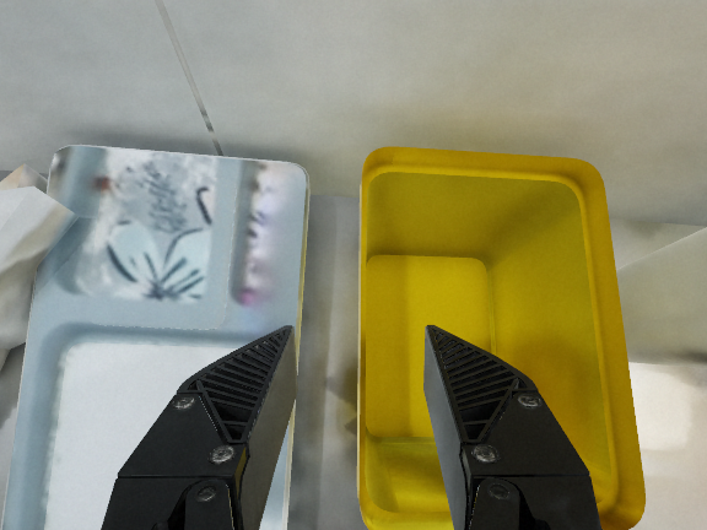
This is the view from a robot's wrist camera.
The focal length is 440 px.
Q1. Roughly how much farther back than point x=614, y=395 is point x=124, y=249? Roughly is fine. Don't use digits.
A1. Four centimetres.

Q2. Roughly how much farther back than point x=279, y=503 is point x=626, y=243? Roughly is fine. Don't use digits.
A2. Ten centimetres.

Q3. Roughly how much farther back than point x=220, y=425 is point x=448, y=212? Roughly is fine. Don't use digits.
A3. Thirteen centimetres.

